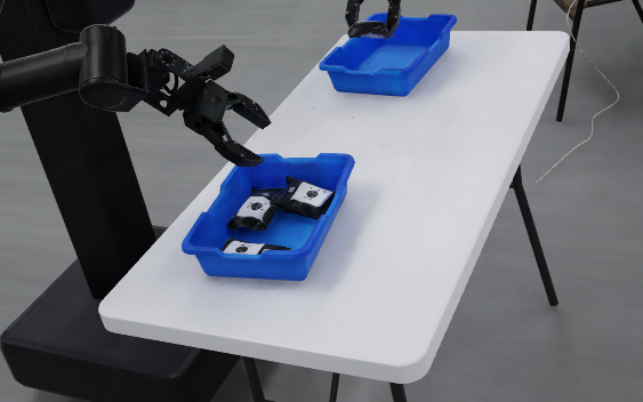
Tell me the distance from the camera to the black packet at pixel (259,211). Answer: 1.7 m
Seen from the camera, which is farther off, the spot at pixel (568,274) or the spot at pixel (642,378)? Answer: The spot at pixel (568,274)
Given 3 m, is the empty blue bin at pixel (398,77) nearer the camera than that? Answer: Yes
